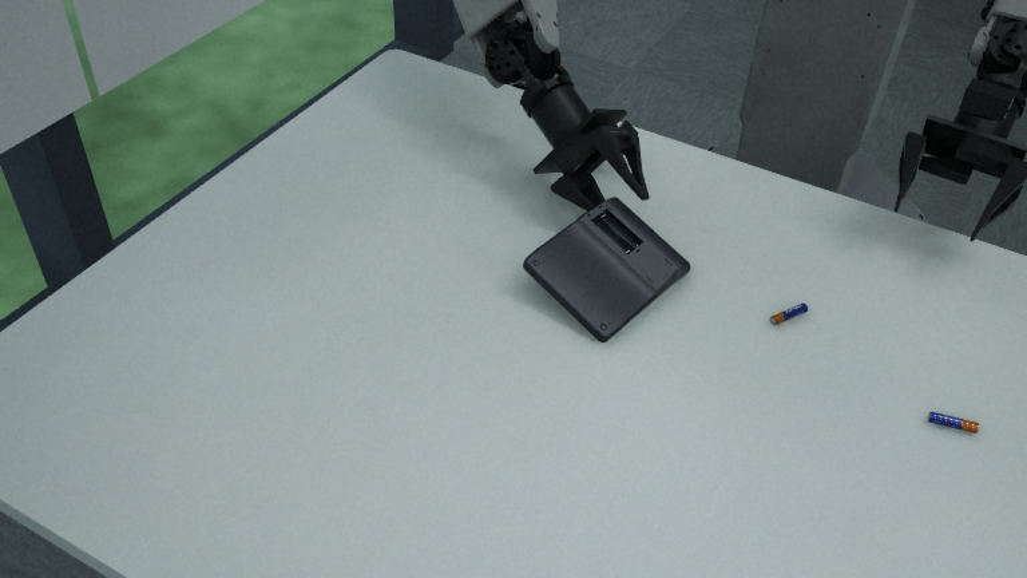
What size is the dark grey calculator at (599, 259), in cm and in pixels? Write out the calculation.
True size ≈ 11.8 cm
Endpoints: (566, 226), (647, 306)
Size in the image = √((647 − 566)² + (306 − 226)²) = 114 px
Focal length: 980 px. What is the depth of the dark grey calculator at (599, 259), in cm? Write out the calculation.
Depth = focal length × true size / size in the image = 980 × 11.8 / 114 = 101.4 cm
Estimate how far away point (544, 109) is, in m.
1.06
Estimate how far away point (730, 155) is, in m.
1.92
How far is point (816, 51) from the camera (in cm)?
137.8
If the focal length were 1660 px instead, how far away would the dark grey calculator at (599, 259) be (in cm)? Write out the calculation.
Depth = focal length × true size / size in the image = 1660 × 11.8 / 114 = 171.8 cm
